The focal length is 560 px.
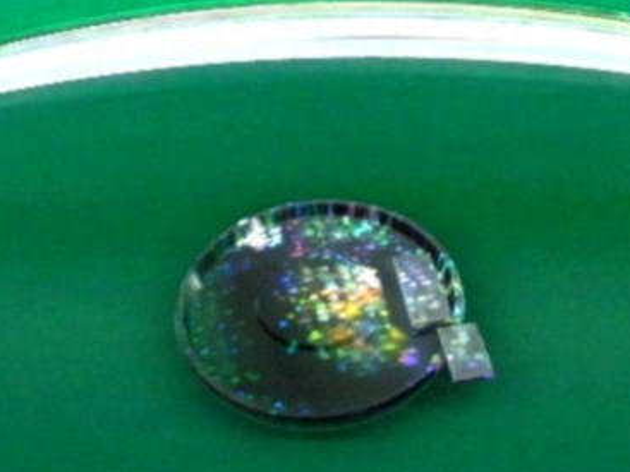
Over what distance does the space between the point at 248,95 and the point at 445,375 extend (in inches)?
3.89

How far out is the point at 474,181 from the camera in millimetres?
115

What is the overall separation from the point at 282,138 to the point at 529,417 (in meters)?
0.085

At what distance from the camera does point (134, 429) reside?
77mm

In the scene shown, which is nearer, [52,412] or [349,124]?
[52,412]

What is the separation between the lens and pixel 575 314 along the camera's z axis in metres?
0.086

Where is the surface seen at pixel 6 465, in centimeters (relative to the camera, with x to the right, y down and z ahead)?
(-4.9, 3.4, 7.3)

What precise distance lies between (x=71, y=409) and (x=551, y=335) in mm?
78

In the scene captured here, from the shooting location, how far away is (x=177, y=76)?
16.4 centimetres

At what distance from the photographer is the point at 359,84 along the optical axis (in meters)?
0.150

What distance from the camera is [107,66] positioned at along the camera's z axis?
0.566 ft

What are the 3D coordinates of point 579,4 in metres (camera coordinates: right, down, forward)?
(0.106, -0.100, 0.203)

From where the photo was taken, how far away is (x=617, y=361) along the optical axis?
0.257 ft

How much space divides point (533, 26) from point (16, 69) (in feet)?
0.609

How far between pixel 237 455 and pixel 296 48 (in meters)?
0.127

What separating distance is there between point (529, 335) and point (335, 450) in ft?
0.119

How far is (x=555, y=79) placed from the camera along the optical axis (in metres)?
0.150

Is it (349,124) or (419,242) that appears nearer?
(419,242)

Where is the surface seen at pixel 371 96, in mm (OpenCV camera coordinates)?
(14, -37, 144)

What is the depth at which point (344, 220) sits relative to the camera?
0.096m
